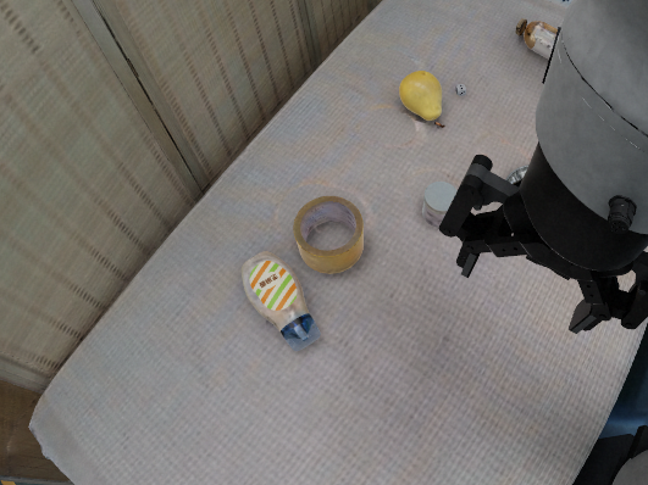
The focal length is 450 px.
| true width of the sauce bottle @ x=271, y=284 | 0.069 m |
| Euclidean distance the sauce bottle @ x=271, y=284 to the yellow pear @ x=415, y=95 | 0.384 m |
| distance camera to the sauce bottle @ x=271, y=284 | 0.605 m |
